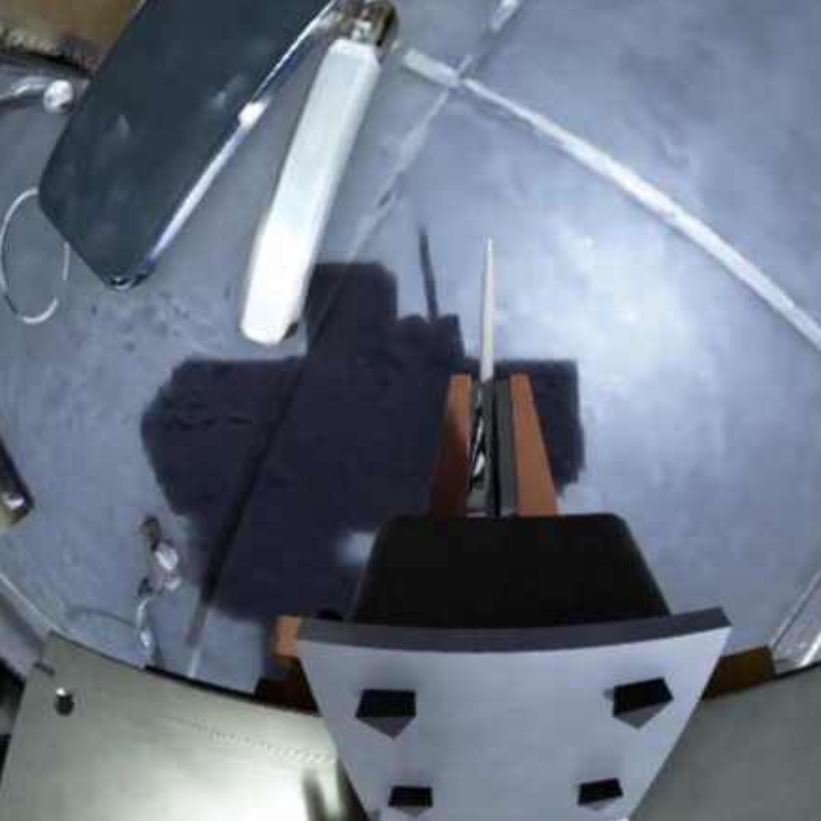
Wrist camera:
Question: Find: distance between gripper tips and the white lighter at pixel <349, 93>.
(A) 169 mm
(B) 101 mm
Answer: (B)

